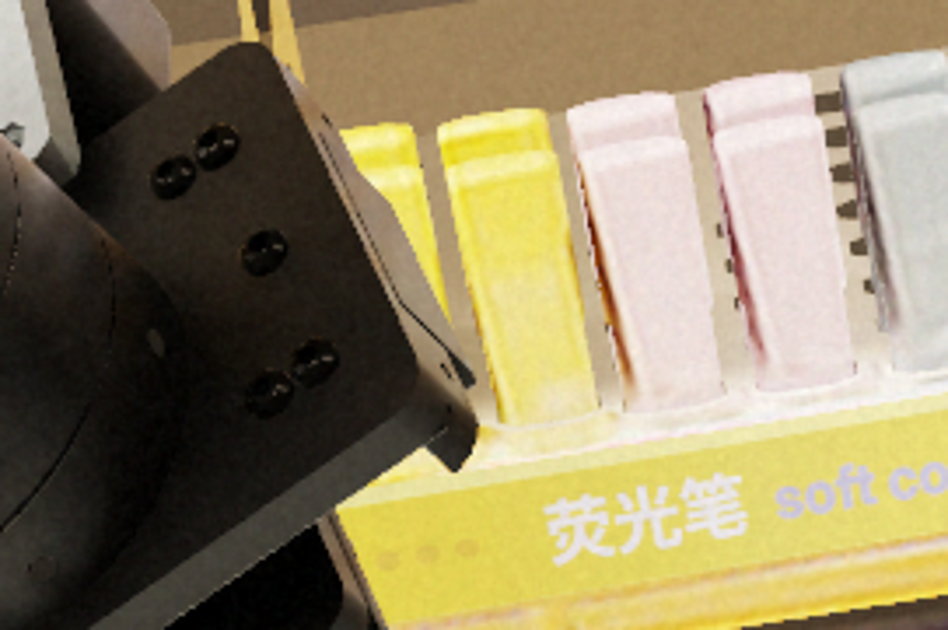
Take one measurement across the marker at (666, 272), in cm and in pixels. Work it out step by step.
Real span ≈ 2.1 cm
Endpoints: (598, 284), (706, 266)
Span in the image = √((706 − 598)² + (284 − 266)²) = 109 px
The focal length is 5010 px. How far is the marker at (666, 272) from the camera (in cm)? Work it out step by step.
Depth = focal length × real span / span in the image = 5010 × 2.1 / 109 = 96.5 cm
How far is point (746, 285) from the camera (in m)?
0.99
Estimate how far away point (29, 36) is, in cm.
58.0
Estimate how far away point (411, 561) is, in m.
1.00
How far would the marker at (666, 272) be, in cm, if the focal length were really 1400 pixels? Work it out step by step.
Depth = focal length × real span / span in the image = 1400 × 2.1 / 109 = 27.0 cm
